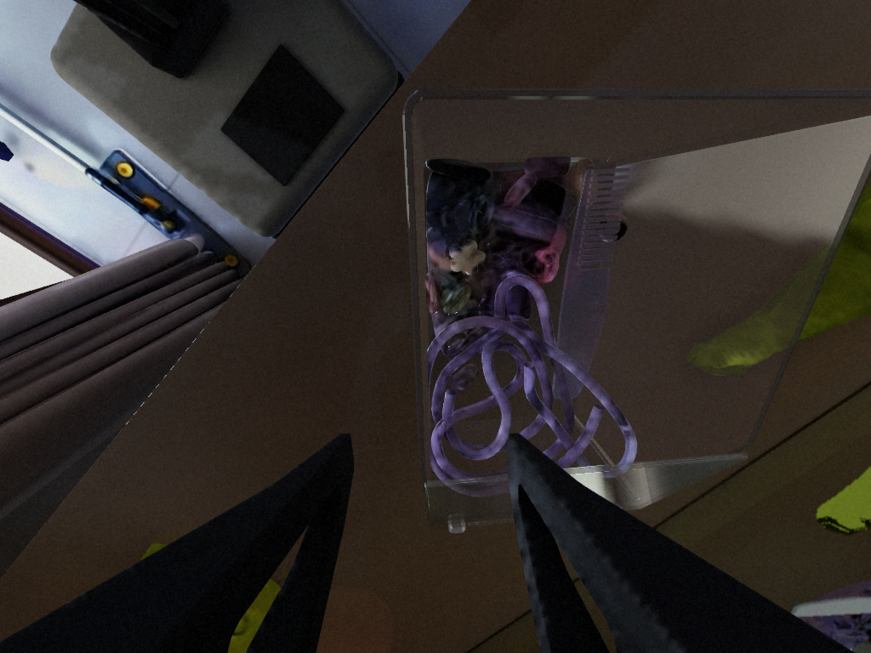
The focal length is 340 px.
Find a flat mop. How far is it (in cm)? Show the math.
Position in the image: (142, 196)
Endpoints: (117, 197), (141, 165)
Size in pixels = √((141 - 117)² + (197 - 165)²) = 40 px
Real size ≈ 9.8 cm
Depth = focal length × real size / size in pixels = 340 × 9.8 / 40 = 83.3 cm
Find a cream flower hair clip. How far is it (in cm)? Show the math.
Position in the image: (467, 255)
Endpoints: (451, 257), (485, 257)
Size in pixels = 485 - 451 = 34 px
Real size ≈ 1.7 cm
Depth = focal length × real size / size in pixels = 340 × 1.7 / 34 = 17.0 cm
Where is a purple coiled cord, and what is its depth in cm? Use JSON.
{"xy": [530, 344], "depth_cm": 18.4}
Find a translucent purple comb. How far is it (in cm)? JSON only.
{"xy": [589, 317], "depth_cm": 20.0}
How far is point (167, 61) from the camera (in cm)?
58.3
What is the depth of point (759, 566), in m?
0.258
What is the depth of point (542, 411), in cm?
18.5
